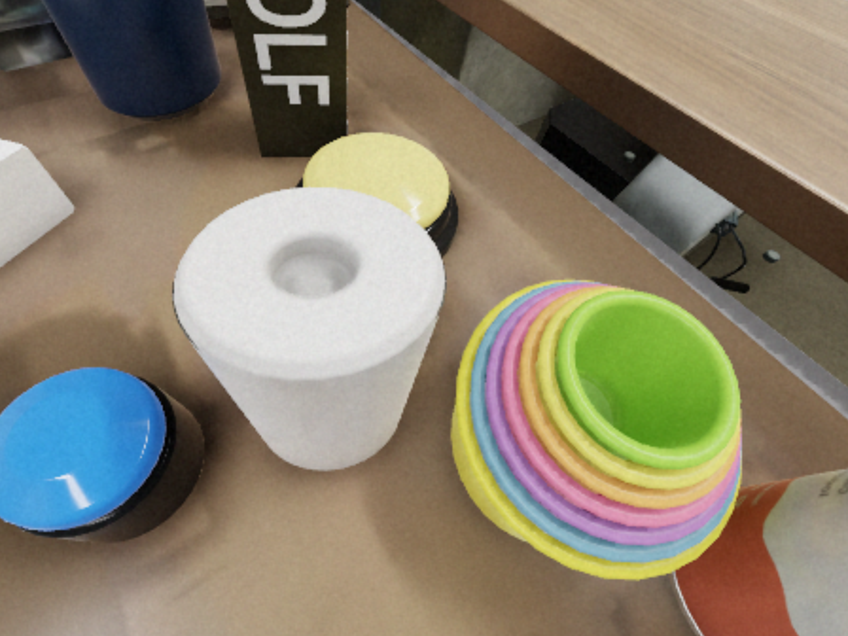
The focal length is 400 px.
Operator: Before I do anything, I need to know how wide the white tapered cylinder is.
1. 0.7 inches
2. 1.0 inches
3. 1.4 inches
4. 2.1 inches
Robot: 4
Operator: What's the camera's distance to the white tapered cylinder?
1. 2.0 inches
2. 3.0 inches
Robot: 2
